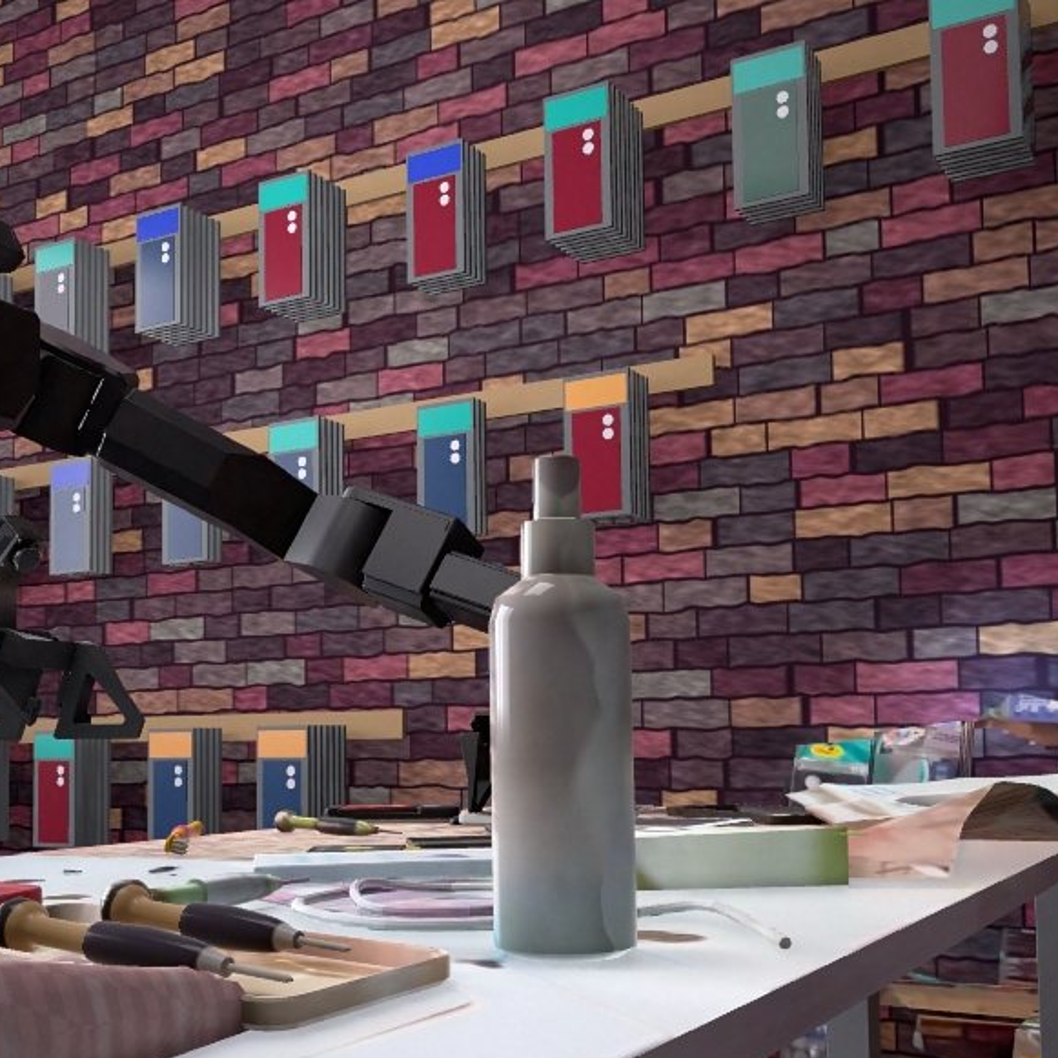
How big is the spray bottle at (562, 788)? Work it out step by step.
Real span ≈ 12.8 cm
Edges: (558, 574), (566, 961)
Span in pixels = √((566 − 558)² + (961 − 574)²) = 387 px
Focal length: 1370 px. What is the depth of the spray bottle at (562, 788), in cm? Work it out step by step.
Depth = focal length × real span / span in pixels = 1370 × 12.8 / 387 = 45.3 cm
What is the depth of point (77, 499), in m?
2.514
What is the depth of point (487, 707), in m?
2.137
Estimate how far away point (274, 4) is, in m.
2.429
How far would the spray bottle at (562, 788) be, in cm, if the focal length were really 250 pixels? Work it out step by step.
Depth = focal length × real span / span in pixels = 250 × 12.8 / 387 = 8.3 cm
